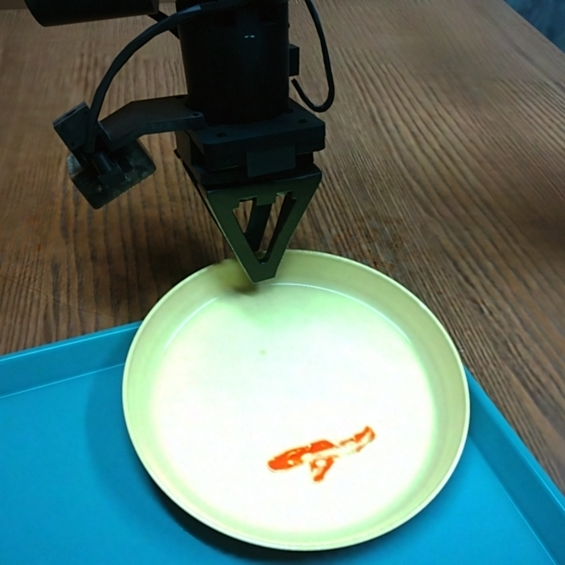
By my estimate, the spot at pixel 319,484 is 32.3cm from the camera.
The camera is separated from the spot at pixel 200,389 by 35.5cm.
In this photo, of the spot at pixel 494,276 and the spot at pixel 414,374, the more distant one is the spot at pixel 494,276.
The distance between the camera and the spot at pixel 290,177 comes out to 34.3cm.
The spot at pixel 95,95 appears at a camera distance of 30.4cm.
Taking depth into account, the spot at pixel 200,389 and the spot at pixel 494,276 are 22.9cm apart.
